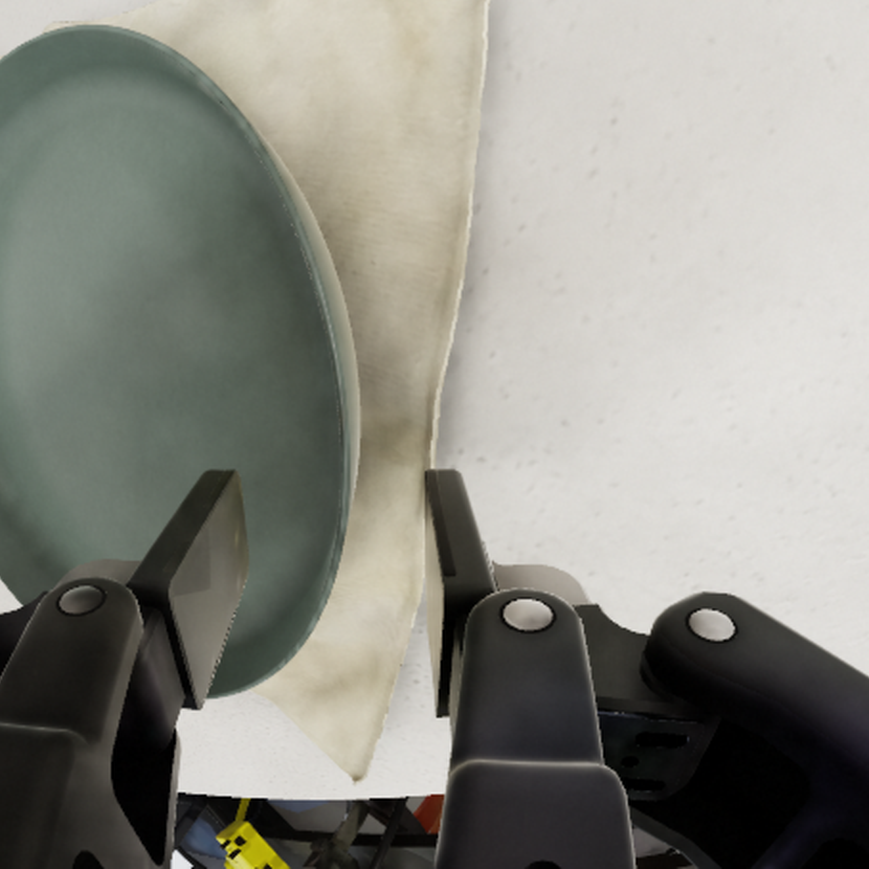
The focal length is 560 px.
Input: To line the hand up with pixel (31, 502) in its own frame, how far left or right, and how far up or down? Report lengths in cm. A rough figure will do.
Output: 17 cm to the left; 7 cm down
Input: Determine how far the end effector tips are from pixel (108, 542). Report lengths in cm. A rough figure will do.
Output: ~17 cm
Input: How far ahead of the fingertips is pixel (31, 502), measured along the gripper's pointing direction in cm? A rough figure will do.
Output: ~13 cm
